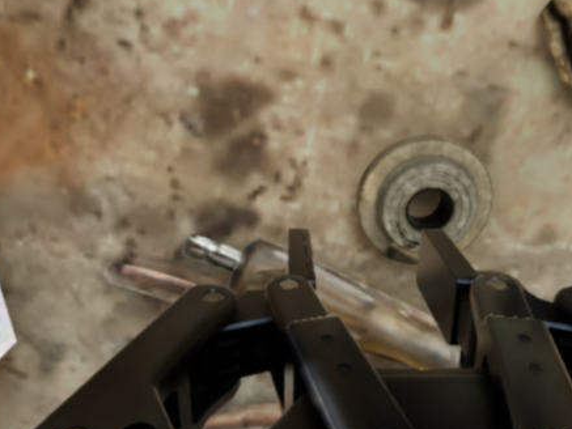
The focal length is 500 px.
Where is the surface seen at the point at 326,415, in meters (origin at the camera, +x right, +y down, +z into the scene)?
(0.007, 0.032, 0.080)

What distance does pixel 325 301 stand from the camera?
0.208m

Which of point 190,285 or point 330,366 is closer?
point 330,366

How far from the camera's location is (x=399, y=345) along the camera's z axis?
216 millimetres

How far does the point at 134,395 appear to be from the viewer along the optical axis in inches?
3.39

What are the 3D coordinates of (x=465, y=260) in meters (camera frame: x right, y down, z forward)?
(0.051, 0.013, 0.143)

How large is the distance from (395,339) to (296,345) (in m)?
0.131

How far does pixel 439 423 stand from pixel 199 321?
0.052m

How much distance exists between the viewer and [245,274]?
0.204 meters

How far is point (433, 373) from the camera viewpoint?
9.8 cm

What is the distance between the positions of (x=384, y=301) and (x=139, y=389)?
0.490 ft

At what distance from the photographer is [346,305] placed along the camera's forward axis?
0.211 m

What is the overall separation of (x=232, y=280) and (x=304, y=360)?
123 millimetres

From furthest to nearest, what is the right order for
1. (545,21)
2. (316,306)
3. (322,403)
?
1. (545,21)
2. (316,306)
3. (322,403)

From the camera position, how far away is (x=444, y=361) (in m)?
0.223

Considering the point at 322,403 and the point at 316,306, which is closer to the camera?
the point at 322,403

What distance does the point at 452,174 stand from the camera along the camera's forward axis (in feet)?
0.668
